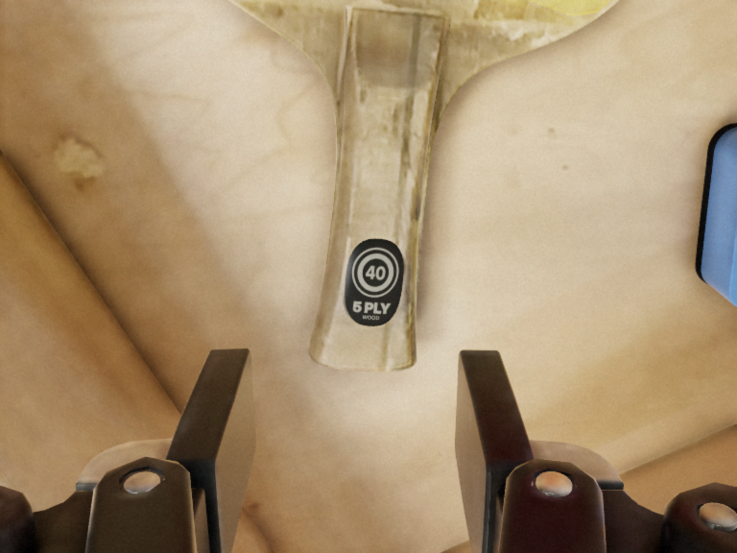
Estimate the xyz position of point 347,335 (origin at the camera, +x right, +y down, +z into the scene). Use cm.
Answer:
(-0.6, 1.7, 23.2)

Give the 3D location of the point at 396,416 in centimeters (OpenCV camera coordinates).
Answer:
(1.0, 4.7, 27.1)

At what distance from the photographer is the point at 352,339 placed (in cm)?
23.2

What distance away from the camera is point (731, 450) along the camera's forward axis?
10.68 inches

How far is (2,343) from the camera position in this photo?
188 millimetres

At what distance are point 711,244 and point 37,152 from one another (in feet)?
0.663

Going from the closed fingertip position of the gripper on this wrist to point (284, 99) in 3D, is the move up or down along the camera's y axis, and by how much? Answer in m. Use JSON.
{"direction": "up", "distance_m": 0.072}

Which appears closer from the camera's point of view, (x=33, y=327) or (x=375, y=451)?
(x=33, y=327)

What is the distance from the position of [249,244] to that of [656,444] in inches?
6.22

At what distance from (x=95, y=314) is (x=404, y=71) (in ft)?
0.380

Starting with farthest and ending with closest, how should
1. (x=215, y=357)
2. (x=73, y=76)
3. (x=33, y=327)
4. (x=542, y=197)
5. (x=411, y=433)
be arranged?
(x=411, y=433) > (x=542, y=197) > (x=73, y=76) > (x=33, y=327) > (x=215, y=357)

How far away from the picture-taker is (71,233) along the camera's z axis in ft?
0.791

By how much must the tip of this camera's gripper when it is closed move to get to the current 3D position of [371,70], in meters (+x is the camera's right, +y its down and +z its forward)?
(0.004, -0.075, 0.062)

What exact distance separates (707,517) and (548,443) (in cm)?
2.8

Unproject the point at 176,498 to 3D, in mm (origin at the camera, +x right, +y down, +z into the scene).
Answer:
(-23, 27, 96)

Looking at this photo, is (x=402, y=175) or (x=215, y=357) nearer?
(x=215, y=357)

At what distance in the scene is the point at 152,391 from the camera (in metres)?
0.253

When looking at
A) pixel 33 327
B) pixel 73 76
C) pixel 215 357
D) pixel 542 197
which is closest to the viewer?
pixel 215 357

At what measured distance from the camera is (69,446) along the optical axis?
195mm

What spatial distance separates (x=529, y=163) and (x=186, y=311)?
115mm

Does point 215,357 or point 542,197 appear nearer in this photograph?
point 215,357

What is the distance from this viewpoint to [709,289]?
26.1 cm

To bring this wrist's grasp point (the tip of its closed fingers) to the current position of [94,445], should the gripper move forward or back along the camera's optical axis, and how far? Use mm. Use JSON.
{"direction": "forward", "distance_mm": 59}

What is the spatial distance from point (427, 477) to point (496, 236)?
3.56 inches

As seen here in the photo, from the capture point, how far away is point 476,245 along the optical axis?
0.251m

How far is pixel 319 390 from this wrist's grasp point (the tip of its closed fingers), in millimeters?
120

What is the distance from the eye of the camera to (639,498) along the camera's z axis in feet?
0.892
